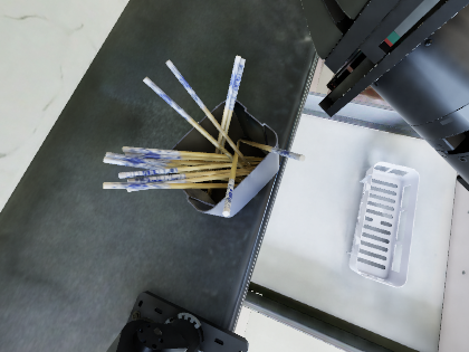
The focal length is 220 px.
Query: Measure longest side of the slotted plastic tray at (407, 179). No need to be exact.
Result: 11 inches
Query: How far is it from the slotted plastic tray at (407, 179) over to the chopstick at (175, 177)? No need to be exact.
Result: 21 inches
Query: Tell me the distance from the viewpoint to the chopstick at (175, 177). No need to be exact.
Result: 12 inches
